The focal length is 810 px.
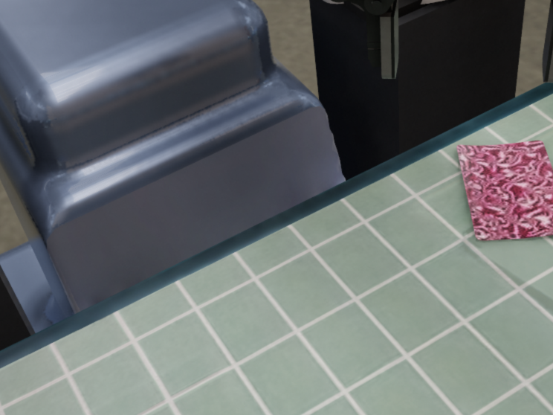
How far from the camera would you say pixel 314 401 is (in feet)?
1.347

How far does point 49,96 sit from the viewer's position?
0.596m

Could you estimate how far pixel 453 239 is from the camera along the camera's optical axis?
479 mm

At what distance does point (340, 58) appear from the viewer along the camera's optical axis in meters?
0.768

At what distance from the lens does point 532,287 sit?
1.466 feet

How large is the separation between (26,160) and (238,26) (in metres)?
0.203

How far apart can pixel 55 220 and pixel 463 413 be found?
35.0 cm

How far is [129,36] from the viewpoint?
63.1 centimetres

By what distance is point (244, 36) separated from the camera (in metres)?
0.648

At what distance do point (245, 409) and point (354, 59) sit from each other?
41.9 cm

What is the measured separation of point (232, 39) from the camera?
64.4cm

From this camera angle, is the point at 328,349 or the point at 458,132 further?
the point at 458,132

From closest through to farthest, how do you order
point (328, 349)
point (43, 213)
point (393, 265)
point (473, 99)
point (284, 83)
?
point (328, 349), point (393, 265), point (43, 213), point (284, 83), point (473, 99)

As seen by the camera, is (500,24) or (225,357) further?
(500,24)

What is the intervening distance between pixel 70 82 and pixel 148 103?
0.062m

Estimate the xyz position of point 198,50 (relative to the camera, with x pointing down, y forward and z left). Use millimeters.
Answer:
(-123, 634, 62)

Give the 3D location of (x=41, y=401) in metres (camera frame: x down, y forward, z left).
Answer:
(0.103, 0.430, 0.125)
